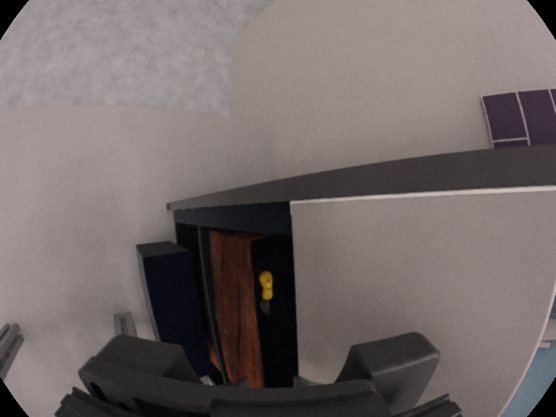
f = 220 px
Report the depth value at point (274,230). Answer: Approx. 18.1 cm.
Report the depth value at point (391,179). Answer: Approx. 9.1 cm.
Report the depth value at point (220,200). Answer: Approx. 22.0 cm.
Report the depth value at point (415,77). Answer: Approx. 29.1 cm.
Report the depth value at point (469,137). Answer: Approx. 24.0 cm.
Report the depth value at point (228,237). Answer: Approx. 26.0 cm.
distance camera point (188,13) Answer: Approx. 61.8 cm.
